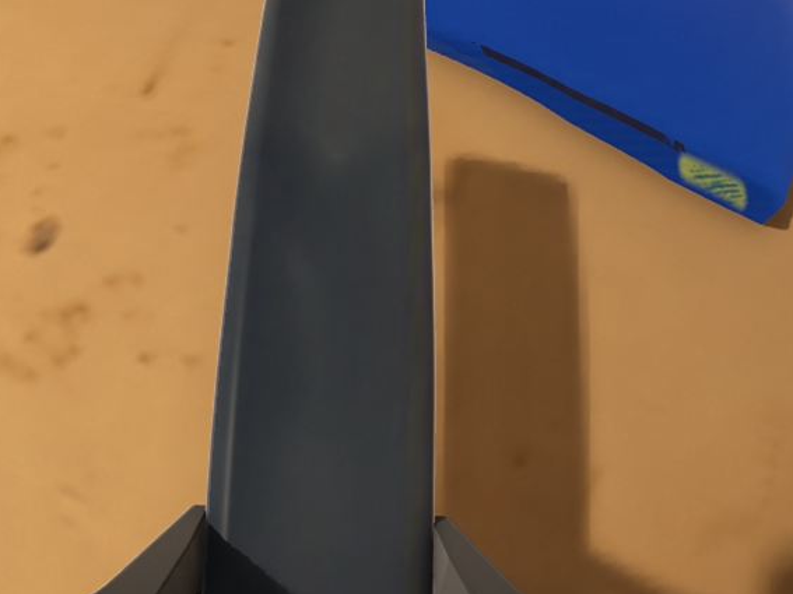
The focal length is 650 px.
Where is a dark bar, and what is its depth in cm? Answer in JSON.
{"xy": [337, 464], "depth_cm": 9.9}
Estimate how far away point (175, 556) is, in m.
0.082
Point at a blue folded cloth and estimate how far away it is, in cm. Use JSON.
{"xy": [655, 20], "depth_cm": 20.8}
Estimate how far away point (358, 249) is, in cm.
10.9
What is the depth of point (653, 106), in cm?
20.4
